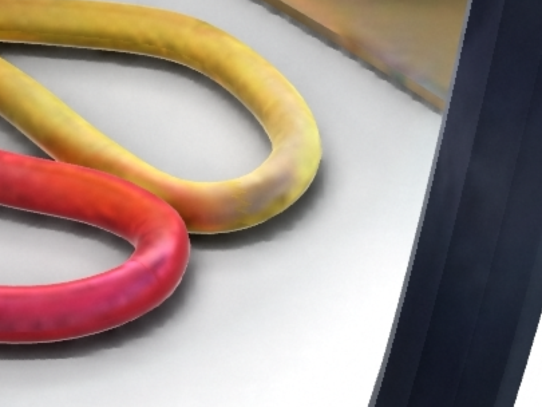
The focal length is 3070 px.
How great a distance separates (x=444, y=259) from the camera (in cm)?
35.3

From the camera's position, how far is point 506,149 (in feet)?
1.125

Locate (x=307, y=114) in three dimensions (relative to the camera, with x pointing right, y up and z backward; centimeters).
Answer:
(0.7, 1.8, -61.0)

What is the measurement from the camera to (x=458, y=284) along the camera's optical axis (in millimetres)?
354

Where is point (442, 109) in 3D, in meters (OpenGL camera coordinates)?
(0.035, 0.019, -0.627)

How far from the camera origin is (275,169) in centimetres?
59.3

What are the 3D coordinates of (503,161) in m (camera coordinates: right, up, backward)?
(0.026, 0.005, -0.344)

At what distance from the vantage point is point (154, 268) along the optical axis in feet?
1.859

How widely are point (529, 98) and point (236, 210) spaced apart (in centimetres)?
25.1

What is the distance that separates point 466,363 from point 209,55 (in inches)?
10.93

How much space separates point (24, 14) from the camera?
64.0 cm

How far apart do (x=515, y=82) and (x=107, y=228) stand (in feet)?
0.843

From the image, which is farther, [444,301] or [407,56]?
[407,56]

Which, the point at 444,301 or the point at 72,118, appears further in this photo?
the point at 72,118

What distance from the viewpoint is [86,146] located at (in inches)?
23.58

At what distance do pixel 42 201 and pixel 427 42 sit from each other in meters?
0.099

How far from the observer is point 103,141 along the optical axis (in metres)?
0.600

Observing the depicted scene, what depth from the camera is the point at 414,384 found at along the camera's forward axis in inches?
14.29

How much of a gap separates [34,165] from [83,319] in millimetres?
45
